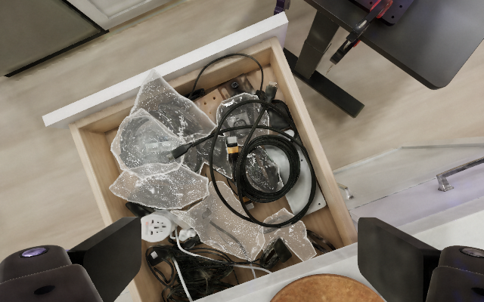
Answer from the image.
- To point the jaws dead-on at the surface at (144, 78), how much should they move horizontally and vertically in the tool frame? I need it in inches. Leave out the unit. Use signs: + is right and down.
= -6.7, -6.0
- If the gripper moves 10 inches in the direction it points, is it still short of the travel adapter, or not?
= Yes.
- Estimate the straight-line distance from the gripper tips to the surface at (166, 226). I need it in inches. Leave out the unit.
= 17.0
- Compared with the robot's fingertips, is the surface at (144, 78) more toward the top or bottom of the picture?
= Top.
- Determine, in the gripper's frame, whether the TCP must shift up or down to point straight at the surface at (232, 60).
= up
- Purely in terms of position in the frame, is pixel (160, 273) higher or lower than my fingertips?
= Lower.
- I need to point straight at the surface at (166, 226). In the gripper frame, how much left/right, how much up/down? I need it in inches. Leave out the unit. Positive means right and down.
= -5.9, 4.7
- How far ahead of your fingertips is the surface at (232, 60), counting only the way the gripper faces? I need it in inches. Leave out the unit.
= 13.8
